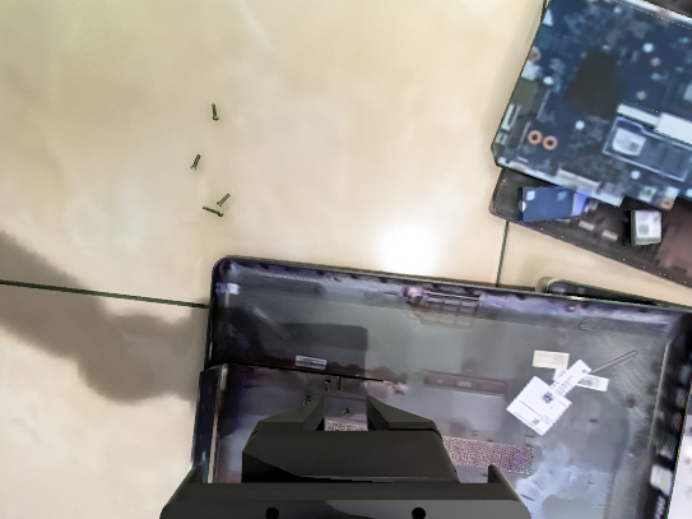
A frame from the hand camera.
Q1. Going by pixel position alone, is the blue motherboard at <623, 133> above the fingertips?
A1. Yes.

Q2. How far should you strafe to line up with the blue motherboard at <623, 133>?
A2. 0.193 metres to the right.

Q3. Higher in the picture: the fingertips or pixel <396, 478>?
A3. The fingertips.

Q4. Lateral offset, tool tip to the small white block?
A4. 0.216 metres to the right.

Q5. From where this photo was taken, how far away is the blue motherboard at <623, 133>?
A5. 0.203 metres.

